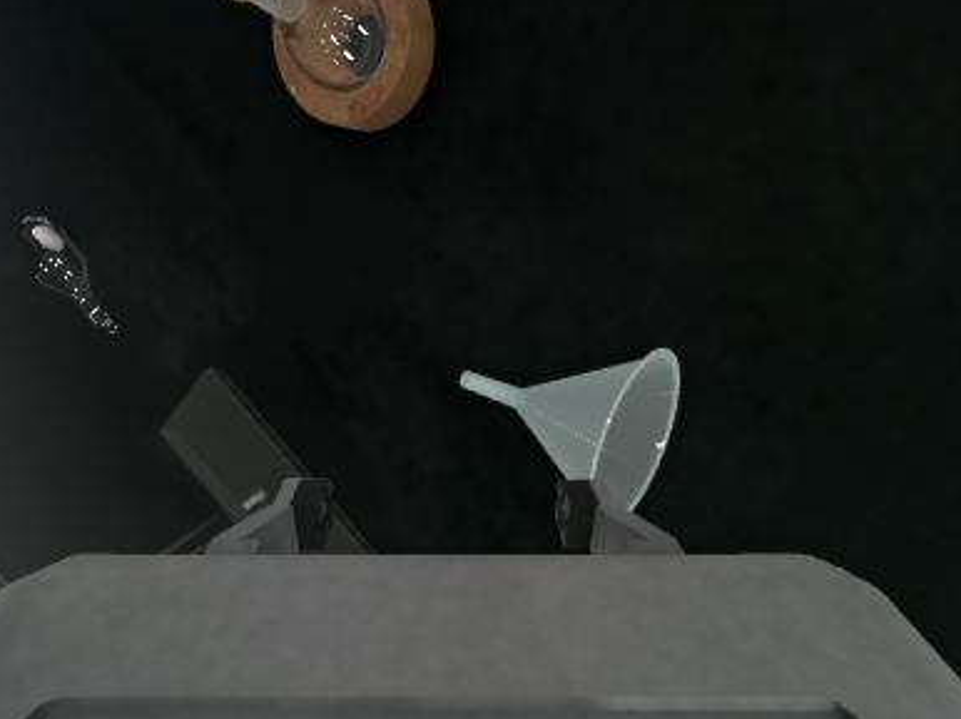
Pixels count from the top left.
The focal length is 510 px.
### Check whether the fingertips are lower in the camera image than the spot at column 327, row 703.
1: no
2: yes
1: no

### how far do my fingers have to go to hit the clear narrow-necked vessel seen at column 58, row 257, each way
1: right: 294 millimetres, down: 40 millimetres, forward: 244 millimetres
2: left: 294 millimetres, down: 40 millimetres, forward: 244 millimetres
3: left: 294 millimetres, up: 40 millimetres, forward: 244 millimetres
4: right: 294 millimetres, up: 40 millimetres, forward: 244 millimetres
3: left: 294 millimetres, up: 40 millimetres, forward: 244 millimetres

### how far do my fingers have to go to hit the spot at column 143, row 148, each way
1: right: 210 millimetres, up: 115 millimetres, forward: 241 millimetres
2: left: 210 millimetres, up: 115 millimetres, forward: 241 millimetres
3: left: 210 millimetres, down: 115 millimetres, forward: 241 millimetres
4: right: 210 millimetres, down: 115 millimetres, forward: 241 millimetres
2: left: 210 millimetres, up: 115 millimetres, forward: 241 millimetres

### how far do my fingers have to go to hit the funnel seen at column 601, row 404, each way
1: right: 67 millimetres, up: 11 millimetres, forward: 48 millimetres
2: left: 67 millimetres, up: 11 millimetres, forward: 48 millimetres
1: right: 67 millimetres, up: 11 millimetres, forward: 48 millimetres

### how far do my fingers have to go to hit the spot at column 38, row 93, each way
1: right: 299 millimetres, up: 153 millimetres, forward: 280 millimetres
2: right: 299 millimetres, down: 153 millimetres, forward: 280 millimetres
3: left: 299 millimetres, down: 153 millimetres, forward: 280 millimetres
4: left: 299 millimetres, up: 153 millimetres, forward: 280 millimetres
4: left: 299 millimetres, up: 153 millimetres, forward: 280 millimetres

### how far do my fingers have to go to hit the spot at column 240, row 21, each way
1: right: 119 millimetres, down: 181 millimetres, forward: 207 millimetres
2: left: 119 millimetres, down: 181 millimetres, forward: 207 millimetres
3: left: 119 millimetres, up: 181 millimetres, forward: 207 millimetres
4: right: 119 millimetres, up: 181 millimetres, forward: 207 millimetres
3: left: 119 millimetres, up: 181 millimetres, forward: 207 millimetres

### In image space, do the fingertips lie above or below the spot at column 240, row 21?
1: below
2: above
1: below

